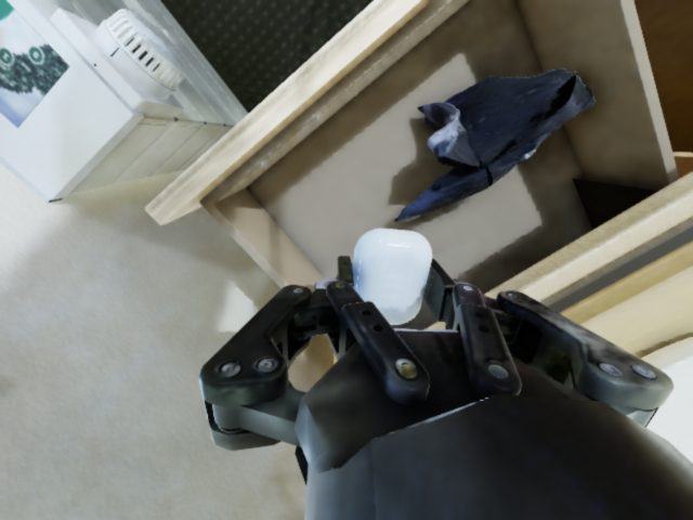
**Question:** Depth of the crumpled dark cloth seen at x=485, y=148 from the viewer?
**Answer:** 251mm

**Question:** Which side would I find the crumpled dark cloth seen at x=485, y=148 on relative to my fingers, left or right?
**Answer:** right

**Question:** What vertical offset, in the gripper frame, lies between the crumpled dark cloth seen at x=485, y=148 and the gripper's approach axis?
**Answer:** up by 69mm

